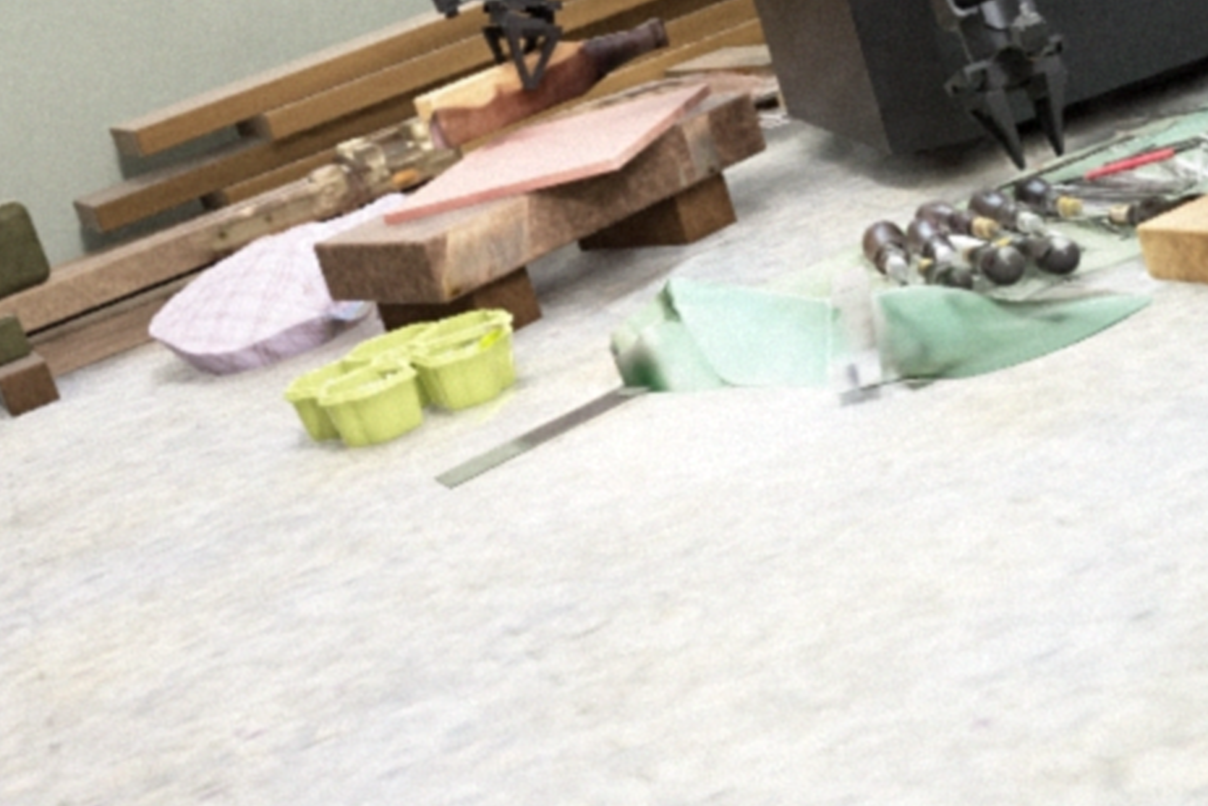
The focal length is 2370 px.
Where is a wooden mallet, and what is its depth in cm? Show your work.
Location: (571, 61)
Endpoints: (423, 127), (666, 31)
Apparent span = sqrt((666 - 423)^2 + (127 - 31)^2) = 261 px
True span: about 31.4 cm
Depth = focal length * true span / apparent span = 2370 * 31.4 / 261 = 285.1 cm
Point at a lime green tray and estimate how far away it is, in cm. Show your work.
Location: (448, 375)
Endpoints: (300, 421), (511, 338)
Apparent span = sqrt((511 - 300)^2 + (421 - 338)^2) = 227 px
True span: about 21.9 cm
Depth = focal length * true span / apparent span = 2370 * 21.9 / 227 = 228.6 cm
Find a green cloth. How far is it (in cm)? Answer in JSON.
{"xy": [686, 346], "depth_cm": 203.2}
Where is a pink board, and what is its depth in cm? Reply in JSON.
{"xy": [607, 134], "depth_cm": 254.4}
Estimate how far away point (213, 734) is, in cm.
157.2
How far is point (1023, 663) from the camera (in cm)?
125.6
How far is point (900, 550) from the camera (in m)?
1.478
